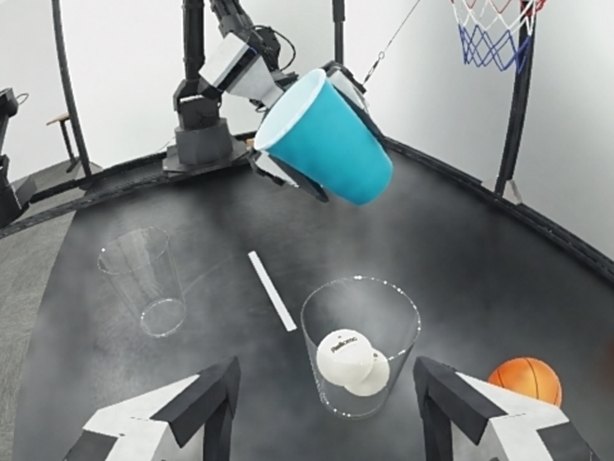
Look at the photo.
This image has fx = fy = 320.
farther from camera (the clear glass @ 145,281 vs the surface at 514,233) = the surface at 514,233
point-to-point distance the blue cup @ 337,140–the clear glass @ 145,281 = 8 inches
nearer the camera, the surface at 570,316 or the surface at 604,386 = the surface at 604,386
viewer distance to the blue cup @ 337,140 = 10 inches
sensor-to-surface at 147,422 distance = 3 inches
